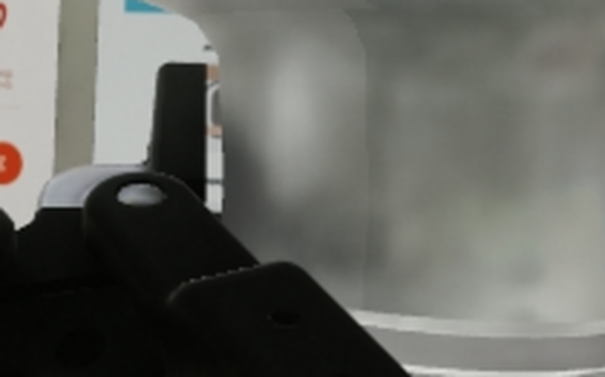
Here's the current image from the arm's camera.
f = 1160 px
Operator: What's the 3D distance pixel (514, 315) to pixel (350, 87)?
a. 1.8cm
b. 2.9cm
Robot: b
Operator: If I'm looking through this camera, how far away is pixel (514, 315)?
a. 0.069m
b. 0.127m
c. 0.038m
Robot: b
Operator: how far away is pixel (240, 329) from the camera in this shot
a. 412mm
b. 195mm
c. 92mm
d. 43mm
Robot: c
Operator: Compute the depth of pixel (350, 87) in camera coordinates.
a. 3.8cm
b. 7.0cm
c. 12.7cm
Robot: c
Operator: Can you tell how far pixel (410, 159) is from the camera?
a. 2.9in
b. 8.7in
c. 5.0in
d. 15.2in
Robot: c
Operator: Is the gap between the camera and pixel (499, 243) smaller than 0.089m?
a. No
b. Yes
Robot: a
